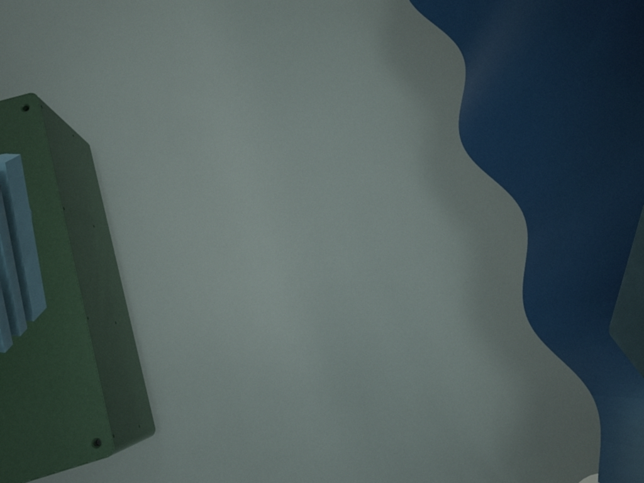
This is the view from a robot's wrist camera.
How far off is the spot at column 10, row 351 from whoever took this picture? It's 75.1 cm away.
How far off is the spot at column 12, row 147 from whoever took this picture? It's 80.5 cm away.
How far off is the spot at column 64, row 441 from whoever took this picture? It's 73.0 cm away.
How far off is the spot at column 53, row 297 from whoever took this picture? It's 76.5 cm away.
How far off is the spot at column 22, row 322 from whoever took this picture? It's 8.2 cm away.
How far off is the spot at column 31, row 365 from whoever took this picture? It's 74.8 cm away.
